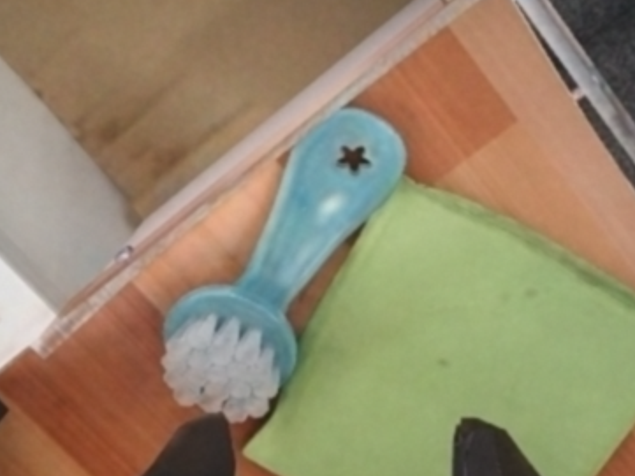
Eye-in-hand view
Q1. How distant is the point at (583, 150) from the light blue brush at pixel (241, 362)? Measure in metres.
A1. 0.111 m

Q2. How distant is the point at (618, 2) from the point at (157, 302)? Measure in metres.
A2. 0.585 m

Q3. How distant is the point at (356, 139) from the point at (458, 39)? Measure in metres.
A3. 0.038 m

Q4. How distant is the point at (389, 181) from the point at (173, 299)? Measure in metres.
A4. 0.076 m

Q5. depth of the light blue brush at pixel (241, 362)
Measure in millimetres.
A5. 244 mm

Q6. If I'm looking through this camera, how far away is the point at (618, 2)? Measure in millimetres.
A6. 727 mm

